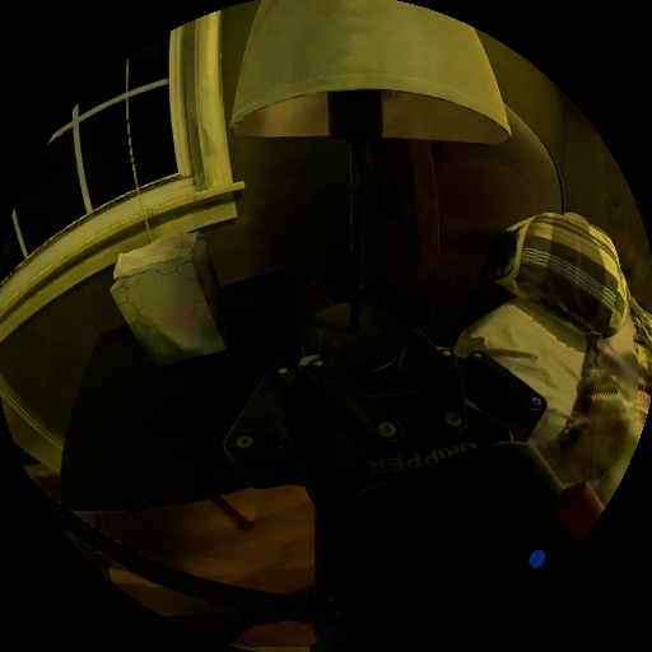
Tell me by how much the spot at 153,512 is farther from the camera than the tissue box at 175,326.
27.3 centimeters

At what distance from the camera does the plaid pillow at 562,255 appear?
27.5 centimeters

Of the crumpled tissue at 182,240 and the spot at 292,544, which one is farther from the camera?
The spot at 292,544

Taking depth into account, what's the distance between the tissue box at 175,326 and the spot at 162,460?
15.2 centimeters

